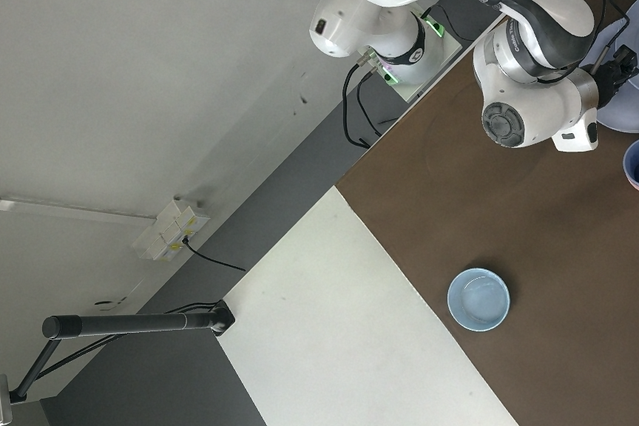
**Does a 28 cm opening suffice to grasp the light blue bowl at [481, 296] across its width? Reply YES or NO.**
YES.

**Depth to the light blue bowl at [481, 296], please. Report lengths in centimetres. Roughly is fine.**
114 cm.

